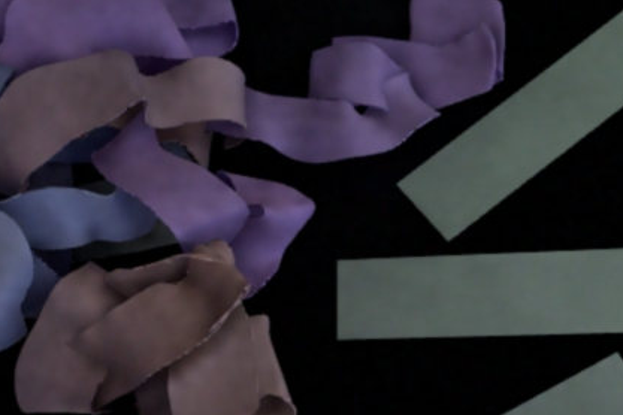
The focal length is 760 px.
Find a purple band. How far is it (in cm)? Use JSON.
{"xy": [441, 73], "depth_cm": 48.4}
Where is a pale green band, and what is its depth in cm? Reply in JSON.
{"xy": [454, 188], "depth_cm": 46.9}
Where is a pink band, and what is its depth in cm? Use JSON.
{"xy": [70, 88], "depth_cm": 42.6}
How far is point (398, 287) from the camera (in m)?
0.456
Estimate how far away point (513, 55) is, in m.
0.493
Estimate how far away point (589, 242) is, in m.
0.448
